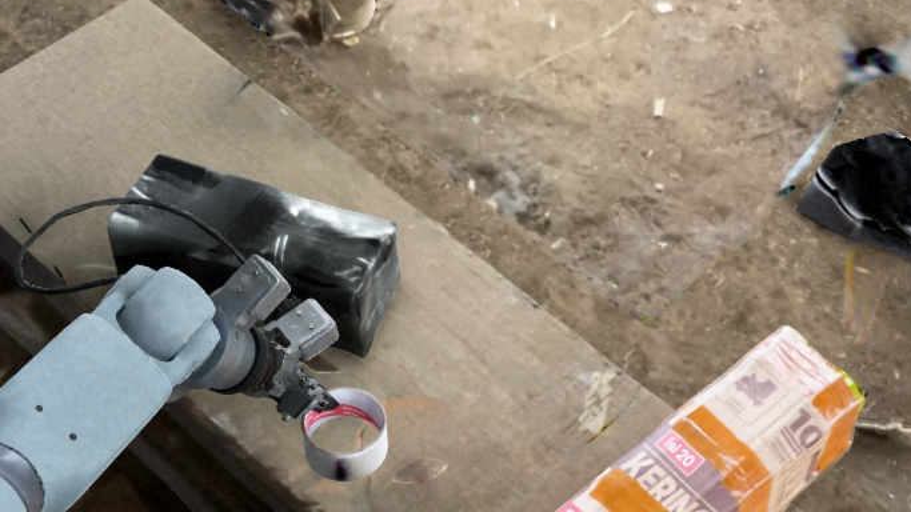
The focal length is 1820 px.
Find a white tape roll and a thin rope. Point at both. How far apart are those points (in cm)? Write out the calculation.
White tape roll: at (360, 400), depth ≈ 178.1 cm
Thin rope: at (858, 423), depth ≈ 223.7 cm
Offset in the image plane ≈ 57.8 cm
Depth offset = 223.7 - 178.1 = 45.6 cm
Distance = √(offset in the image plane² + depth offset²) = √(57.8² + 45.6²) = 73.6 cm
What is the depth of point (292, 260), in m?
1.946
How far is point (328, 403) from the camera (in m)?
1.760
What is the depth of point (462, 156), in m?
2.529
